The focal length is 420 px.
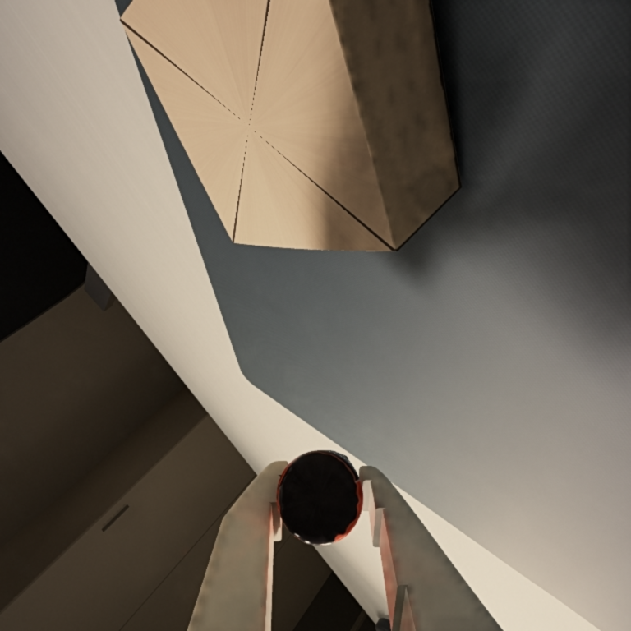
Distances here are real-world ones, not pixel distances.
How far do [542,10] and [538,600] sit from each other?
0.948 feet

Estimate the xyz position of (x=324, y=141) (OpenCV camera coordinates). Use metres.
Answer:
(0.002, -0.036, 0.086)

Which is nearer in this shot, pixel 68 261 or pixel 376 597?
pixel 376 597

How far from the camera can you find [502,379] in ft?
0.476

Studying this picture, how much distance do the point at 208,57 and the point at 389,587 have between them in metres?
0.124

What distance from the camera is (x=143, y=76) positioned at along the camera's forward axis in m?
0.170

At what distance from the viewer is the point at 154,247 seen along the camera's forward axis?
28.6 cm

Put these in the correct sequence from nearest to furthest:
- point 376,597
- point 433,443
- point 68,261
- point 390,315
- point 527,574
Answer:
point 390,315, point 433,443, point 527,574, point 376,597, point 68,261

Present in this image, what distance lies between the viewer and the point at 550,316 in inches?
4.62

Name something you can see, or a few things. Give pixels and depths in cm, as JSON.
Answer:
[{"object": "red cylindrical battery", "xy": [334, 492], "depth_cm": 8.9}]

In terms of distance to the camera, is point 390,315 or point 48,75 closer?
point 390,315

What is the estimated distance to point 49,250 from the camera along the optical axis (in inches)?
42.72

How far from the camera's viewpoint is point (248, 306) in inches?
9.49

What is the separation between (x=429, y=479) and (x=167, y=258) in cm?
21.4

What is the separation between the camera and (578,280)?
106mm

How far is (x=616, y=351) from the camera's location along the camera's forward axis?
111 millimetres

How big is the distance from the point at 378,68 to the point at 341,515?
89 mm

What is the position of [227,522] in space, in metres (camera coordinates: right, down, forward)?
(-0.021, 0.048, 0.097)
